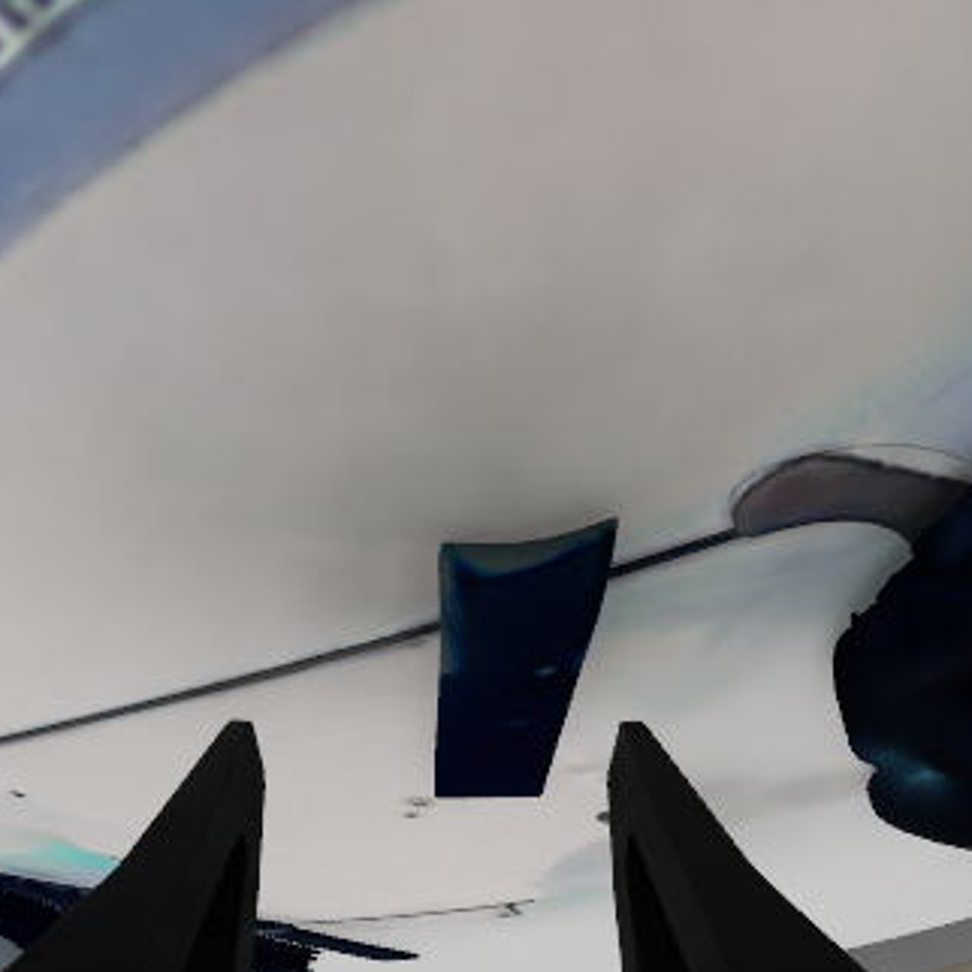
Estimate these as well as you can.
the surface at [98, 713] side relative to gripper (left/right) - left
the dark navy strip at pixel [490, 650] depth (from camera) - 12.8cm
the surface at [390, 777] from gripper fingertips - 7.1cm
side shift to align with the dark navy strip at pixel [490, 650] - 0.8cm to the right
